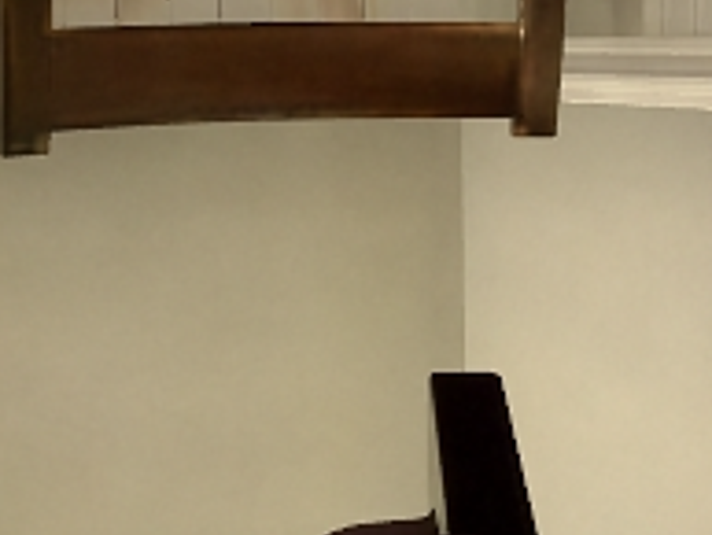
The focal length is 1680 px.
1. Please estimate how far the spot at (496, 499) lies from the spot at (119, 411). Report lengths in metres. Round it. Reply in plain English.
Roughly 1.5 meters.
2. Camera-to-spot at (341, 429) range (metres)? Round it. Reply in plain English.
Looks like 1.7 meters.
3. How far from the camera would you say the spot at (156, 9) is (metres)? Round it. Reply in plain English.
Its depth is about 1.6 meters.
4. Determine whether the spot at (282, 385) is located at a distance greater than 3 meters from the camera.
no
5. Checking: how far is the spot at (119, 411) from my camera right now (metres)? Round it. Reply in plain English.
1.6 meters from the camera.
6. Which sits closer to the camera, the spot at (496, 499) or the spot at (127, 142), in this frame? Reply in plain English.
The spot at (496, 499), by the look of it.
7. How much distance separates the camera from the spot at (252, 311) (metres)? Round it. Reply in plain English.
About 1.7 meters.
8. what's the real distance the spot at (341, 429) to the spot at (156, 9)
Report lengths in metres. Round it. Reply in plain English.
0.5 meters or so.
